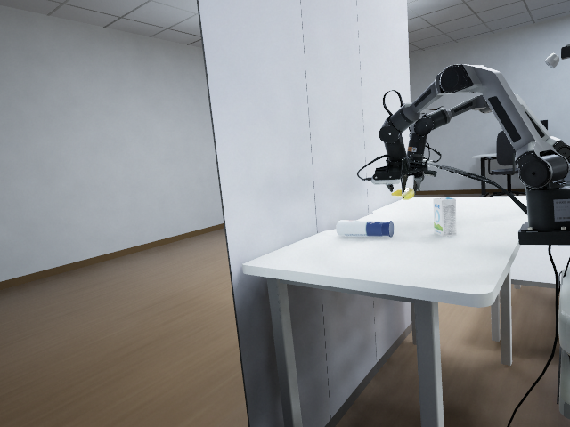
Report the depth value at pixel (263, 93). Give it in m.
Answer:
1.03 metres
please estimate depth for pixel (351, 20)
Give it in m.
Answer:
1.40 metres
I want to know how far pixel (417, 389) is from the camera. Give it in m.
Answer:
1.55 metres
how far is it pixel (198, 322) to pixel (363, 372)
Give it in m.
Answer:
1.30 metres
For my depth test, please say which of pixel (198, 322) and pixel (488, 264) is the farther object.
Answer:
pixel (198, 322)
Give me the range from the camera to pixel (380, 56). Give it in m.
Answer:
1.61 metres
